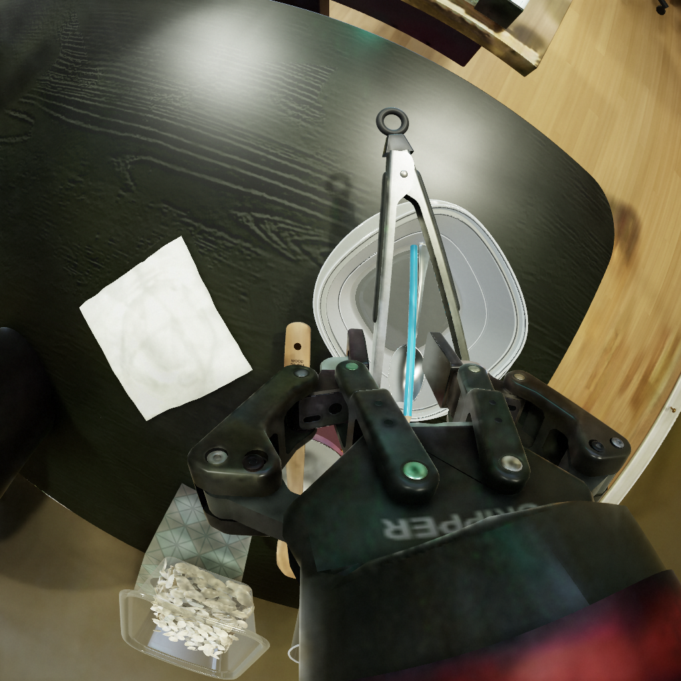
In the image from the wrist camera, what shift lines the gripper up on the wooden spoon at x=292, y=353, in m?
0.064 meters to the left, 0.056 meters down
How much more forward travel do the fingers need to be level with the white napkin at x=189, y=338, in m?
0.161 meters
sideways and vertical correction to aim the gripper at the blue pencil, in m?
0.035 meters to the right, 0.056 meters down
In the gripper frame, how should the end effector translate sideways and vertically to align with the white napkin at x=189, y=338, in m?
0.182 meters to the left, 0.066 meters down
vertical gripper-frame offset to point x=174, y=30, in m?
0.290 meters up
